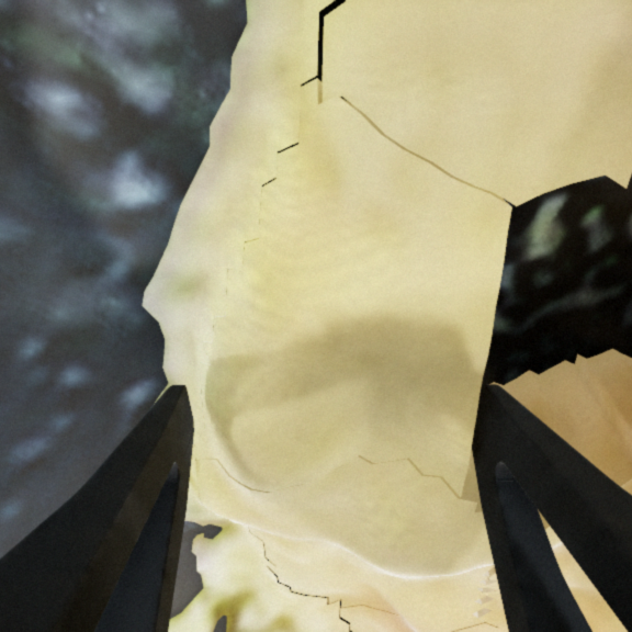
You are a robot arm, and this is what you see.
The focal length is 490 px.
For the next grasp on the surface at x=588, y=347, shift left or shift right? right
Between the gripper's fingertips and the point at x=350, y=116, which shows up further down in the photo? the gripper's fingertips
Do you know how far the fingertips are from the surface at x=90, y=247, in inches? 2.3 in
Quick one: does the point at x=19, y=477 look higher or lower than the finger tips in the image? lower
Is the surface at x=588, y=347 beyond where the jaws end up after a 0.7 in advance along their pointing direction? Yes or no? yes
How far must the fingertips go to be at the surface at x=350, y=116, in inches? 2.2 in
